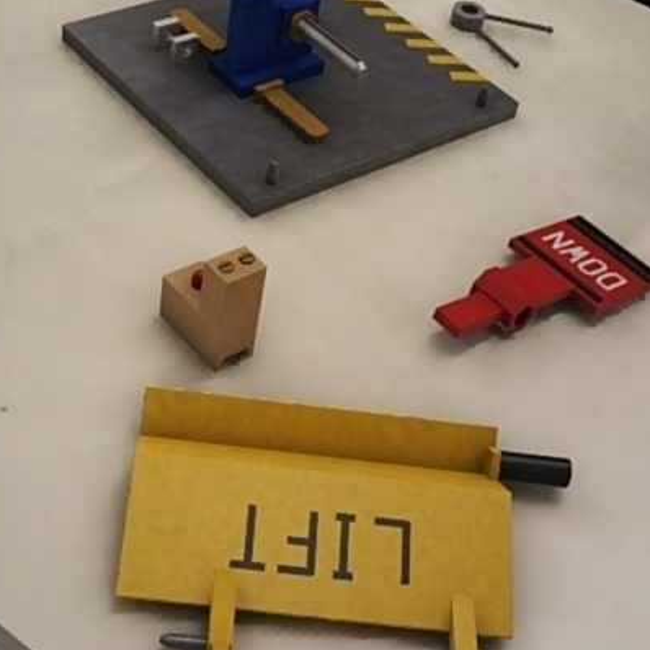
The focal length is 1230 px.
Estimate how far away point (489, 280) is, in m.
0.653
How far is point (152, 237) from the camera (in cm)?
67.6
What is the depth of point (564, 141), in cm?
79.3
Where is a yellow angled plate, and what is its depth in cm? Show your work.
Position in the image: (356, 500)
Edges: (126, 520), (512, 566)
Size in pixels = sqrt((512 - 126)^2 + (566 - 520)^2) = 389 px
True size ≈ 16.6 cm
Distance = focal length * true size / size in pixels = 1230 * 16.6 / 389 = 52.5 cm
